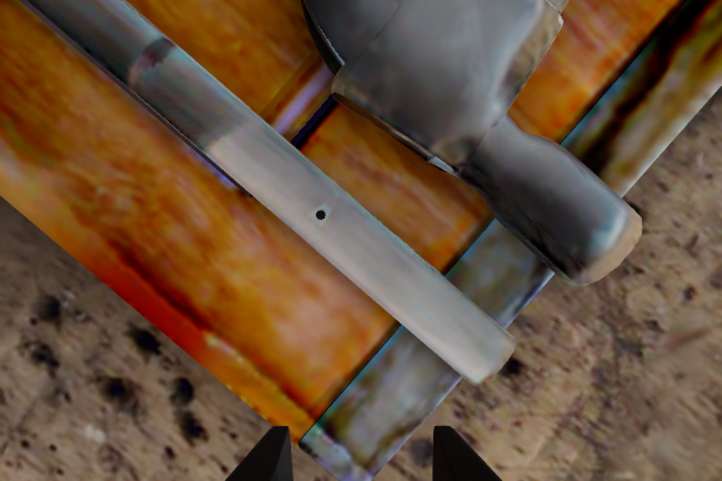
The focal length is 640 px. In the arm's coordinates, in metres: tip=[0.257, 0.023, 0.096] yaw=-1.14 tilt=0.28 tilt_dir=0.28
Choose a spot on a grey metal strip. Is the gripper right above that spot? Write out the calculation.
Grey metal strip: at (409, 279)
Spot straight below the gripper: (347, 330)
Error right in the picture ≈ 0.017 m
Error up in the picture ≈ 0.016 m
Picture right, in the arm's axes = (cos(yaw), sin(yaw)) = (cos(-1.14), sin(-1.14)) = (0.418, -0.909)
Picture up, in the arm's axes = (-sin(yaw), cos(yaw)) = (0.909, 0.418)
Move = error right × picture right + error up × picture up = 0.017 × (0.418, -0.909) + 0.016 × (0.909, 0.418) = (0.022, -0.009) m
Target = tip + move = (0.257, 0.023) + (0.022, -0.009) = (0.279, 0.014) m
Length of the move = √(0.022² + (-0.009)²) = 0.024 m
Lined up (within 0.02 m)? 0.024 ≥ 0.02, so no
